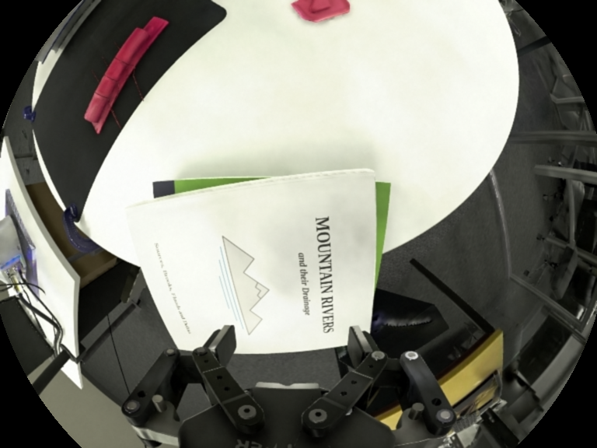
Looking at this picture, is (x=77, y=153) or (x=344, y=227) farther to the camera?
(x=77, y=153)

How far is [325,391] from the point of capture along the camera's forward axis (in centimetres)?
7.8

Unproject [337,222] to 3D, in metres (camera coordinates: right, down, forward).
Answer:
(0.032, -0.002, 0.171)

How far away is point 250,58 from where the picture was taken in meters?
0.20

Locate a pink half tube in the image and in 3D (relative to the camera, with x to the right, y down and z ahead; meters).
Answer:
(104, 96), at (-0.277, -0.181, 0.177)

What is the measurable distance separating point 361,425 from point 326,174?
159 mm

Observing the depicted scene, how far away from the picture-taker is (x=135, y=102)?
0.665 ft

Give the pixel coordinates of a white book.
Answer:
(205, 266)

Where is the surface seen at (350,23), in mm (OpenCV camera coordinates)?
(69, -265, 190)

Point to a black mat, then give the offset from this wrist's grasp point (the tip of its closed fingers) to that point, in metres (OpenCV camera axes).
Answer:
(73, 141), offset (-0.385, -0.226, 0.047)

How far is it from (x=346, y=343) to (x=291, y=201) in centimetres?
16.7

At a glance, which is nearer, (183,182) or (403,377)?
(403,377)

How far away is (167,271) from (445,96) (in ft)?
1.34

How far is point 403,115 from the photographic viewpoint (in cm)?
22.5

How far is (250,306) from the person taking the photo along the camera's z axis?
0.19m

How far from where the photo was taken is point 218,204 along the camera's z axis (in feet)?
0.54

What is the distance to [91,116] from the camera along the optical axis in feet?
0.58

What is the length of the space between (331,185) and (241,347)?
19.5 centimetres

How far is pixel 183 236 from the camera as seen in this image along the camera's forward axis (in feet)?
0.56

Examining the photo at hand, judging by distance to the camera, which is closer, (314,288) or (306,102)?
(314,288)
